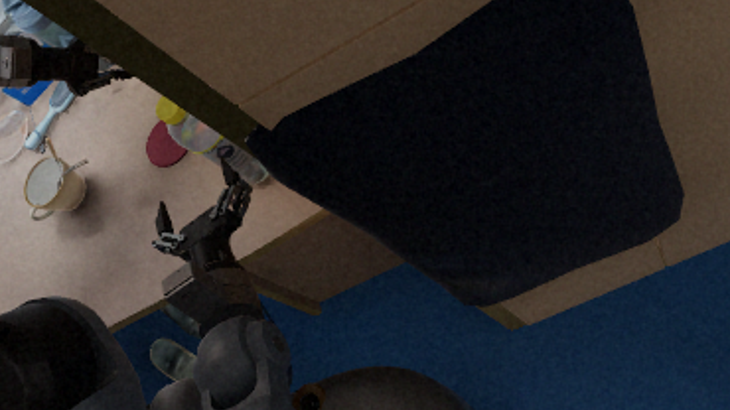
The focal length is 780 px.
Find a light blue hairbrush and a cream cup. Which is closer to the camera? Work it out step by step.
Light blue hairbrush: pixel (62, 97), depth ≈ 144.8 cm
Cream cup: pixel (72, 184), depth ≈ 130.8 cm
Depths: 130.8 < 144.8
Closer to the camera: cream cup
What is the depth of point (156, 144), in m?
1.308
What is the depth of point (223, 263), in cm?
88.9
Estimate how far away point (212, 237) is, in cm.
93.3
